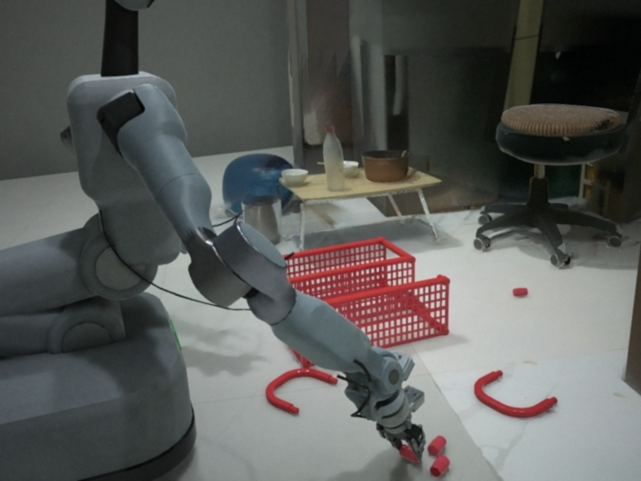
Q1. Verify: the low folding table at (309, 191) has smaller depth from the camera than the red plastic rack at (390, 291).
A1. no

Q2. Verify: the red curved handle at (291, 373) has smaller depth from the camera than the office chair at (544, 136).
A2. yes

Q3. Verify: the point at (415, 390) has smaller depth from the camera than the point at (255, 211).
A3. yes

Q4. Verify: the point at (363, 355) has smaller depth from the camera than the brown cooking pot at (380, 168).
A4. yes

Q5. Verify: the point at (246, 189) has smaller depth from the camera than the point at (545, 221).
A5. no

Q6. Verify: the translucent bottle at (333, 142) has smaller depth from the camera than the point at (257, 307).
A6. no

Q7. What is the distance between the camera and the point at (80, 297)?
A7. 1.27 m

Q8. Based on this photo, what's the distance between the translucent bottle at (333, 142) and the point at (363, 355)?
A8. 1.38 m

